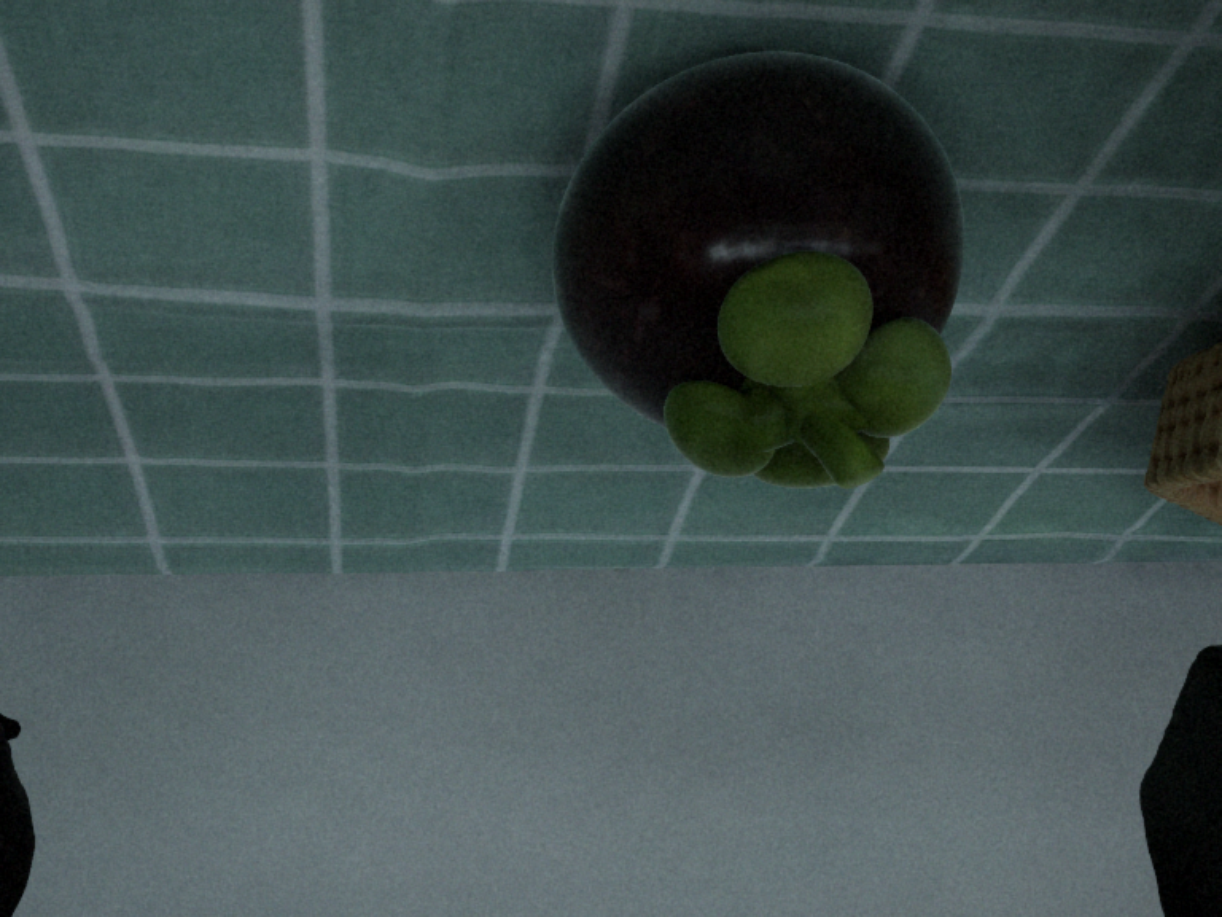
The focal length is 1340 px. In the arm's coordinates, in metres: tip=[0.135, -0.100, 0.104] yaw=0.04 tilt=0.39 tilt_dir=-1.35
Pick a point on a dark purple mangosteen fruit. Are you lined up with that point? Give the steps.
Dark purple mangosteen fruit: pixel (737, 274)
Spot straight below the gripper: above the picture
Offset right in the picture ≈ 0.026 m
Offset up in the picture ≈ -0.037 m
Picture right, in the arm's axes = (cos(yaw), sin(yaw)) = (cos(0.04), sin(0.04)) = (0.999, 0.040)
Picture up, in the arm's axes = (-sin(yaw), cos(yaw)) = (-0.040, 0.999)
Move = offset right × picture right + offset up × picture up = 0.026 × (0.999, 0.040) + (-0.037) × (-0.040, 0.999) = (0.027, -0.036) m
Target = tip + move = (0.135, -0.100) + (0.027, -0.036) = (0.162, -0.136) m
Length of the move = √(0.027² + (-0.036)²) = 0.045 m
Lined up (within 0.02 m)? 0.045 ≥ 0.02, so no
